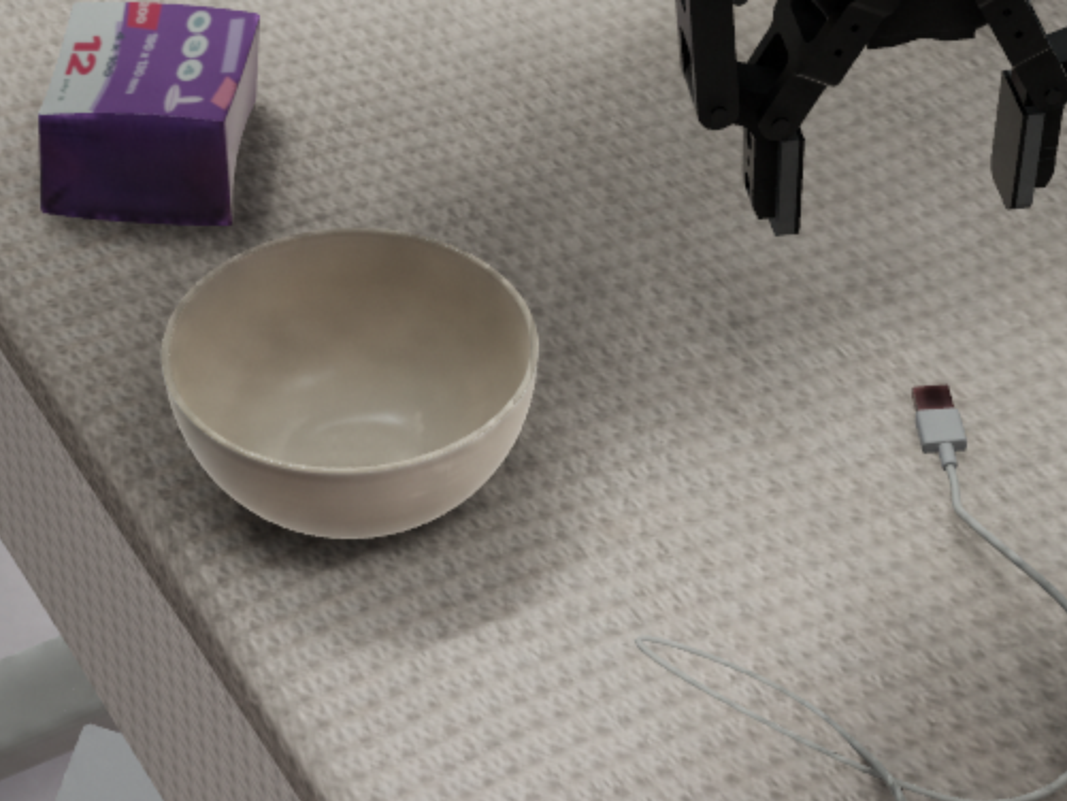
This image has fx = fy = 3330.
Along the camera's viewing axis, the thin cable is 96.1 cm out.
The distance from the purple tissue pack near (111,107) to the thin cable near (1059,785) is 40.4 cm.
The scene depth at the beige bowl is 108.1 cm.
In camera coordinates, the cable plug has a depth of 107.7 cm.
